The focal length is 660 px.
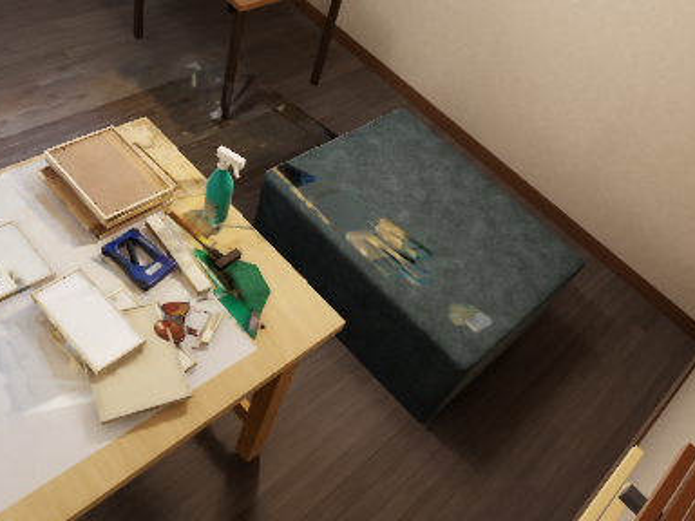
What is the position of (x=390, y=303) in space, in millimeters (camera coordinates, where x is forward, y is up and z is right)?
(2634, -168, 168)

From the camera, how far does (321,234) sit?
2752 mm

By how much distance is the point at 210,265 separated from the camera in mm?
1917

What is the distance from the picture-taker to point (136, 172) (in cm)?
196.7

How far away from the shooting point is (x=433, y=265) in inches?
109.35

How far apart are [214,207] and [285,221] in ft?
3.13

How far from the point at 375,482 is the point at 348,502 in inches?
5.64

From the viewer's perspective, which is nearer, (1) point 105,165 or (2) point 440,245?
(1) point 105,165

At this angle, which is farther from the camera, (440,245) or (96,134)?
(440,245)

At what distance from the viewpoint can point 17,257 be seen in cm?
175.4

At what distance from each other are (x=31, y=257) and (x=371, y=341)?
1.48 metres

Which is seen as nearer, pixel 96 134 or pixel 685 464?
pixel 685 464

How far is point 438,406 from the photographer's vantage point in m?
2.74

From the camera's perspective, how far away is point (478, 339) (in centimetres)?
259.9

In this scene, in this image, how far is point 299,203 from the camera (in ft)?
9.16

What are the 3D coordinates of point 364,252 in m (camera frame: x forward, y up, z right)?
(2.720, 0.033, 0.070)

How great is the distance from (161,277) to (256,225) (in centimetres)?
126.8
